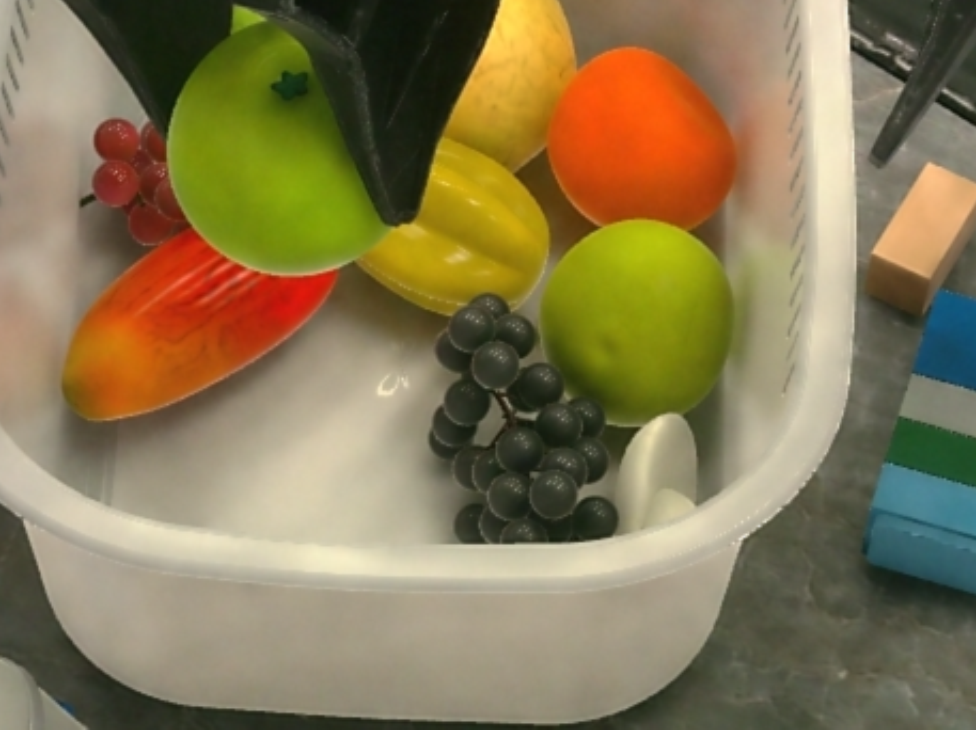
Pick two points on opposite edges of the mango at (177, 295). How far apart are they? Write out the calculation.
Real size ≈ 5.2 cm
Edge pixels: (150, 251), (227, 375)
Apparent size = √((227 − 150)² + (375 − 251)²) = 146 px
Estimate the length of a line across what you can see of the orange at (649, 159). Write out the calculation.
Real size ≈ 7.1 cm
Edge pixels: (570, 80), (707, 217)
Apparent size = √((707 − 570)² + (217 − 80)²) = 194 px
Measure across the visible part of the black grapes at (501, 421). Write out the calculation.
Real size ≈ 6.1 cm
Edge pixels: (429, 431), (604, 408)
Apparent size = √((604 − 429)² + (431 − 408)²) = 177 px
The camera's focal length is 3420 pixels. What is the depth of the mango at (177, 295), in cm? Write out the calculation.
Distance from the camera = focal length × real size / apparent size = 3420 × 5.2 / 146 = 121.8 cm
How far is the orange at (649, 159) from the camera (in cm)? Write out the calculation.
Distance from the camera = focal length × real size / apparent size = 3420 × 7.1 / 194 = 125.2 cm
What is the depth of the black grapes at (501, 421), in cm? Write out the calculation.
Distance from the camera = focal length × real size / apparent size = 3420 × 6.1 / 177 = 117.9 cm
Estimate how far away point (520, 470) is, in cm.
115.9
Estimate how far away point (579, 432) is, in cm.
116.8
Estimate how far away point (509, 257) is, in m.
1.218
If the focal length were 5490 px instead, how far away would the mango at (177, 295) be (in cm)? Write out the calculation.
Distance from the camera = focal length × real size / apparent size = 5490 × 5.2 / 146 = 195.5 cm
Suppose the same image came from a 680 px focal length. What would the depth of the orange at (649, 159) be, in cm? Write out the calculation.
Distance from the camera = focal length × real size / apparent size = 680 × 7.1 / 194 = 24.9 cm
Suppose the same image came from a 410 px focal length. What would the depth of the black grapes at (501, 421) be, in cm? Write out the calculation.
Distance from the camera = focal length × real size / apparent size = 410 × 6.1 / 177 = 14.1 cm
